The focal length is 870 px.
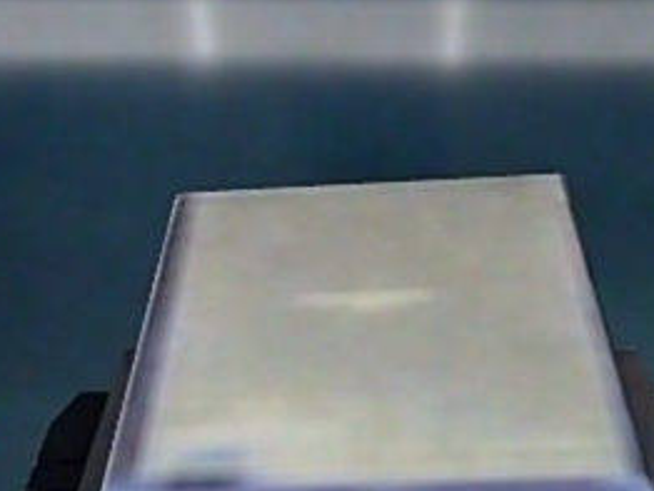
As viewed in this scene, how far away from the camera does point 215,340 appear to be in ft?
0.28

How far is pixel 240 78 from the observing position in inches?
7.16

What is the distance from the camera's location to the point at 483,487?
0.07 meters

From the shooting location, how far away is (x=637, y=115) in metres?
0.19

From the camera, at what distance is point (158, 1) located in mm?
172

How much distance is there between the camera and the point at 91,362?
23.8 cm

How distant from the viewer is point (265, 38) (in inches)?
6.93

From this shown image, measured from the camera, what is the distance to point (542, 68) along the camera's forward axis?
179 mm
